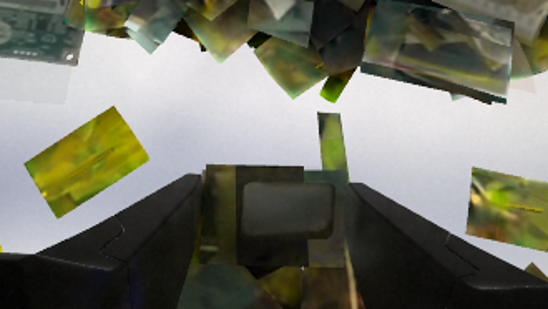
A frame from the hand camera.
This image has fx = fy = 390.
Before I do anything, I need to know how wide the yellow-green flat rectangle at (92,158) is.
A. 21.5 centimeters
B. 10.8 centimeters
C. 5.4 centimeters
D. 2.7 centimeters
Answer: D.
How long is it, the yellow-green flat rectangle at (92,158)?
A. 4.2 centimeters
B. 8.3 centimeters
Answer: A.
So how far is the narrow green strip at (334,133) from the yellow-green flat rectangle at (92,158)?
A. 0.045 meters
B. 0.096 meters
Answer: B.
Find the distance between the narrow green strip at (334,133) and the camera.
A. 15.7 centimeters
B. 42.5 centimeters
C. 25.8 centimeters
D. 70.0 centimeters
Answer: A.
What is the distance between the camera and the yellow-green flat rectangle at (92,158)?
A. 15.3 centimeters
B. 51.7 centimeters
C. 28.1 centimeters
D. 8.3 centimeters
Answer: A.
